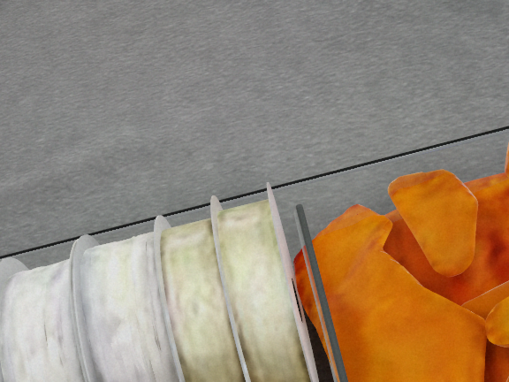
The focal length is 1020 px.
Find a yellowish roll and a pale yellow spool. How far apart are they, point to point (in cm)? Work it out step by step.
Yellowish roll: at (258, 302), depth ≈ 32.1 cm
Pale yellow spool: at (186, 301), depth ≈ 32.3 cm
Gap in the image plane ≈ 2.3 cm
Depth gap = 32.3 - 32.1 = 0.2 cm
Distance = √(gap in the image plane² + depth gap²) = √(2.3² + 0.2²) = 2.3 cm
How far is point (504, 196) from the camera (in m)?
0.379
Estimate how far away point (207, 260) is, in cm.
32.9
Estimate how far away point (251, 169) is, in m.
0.462
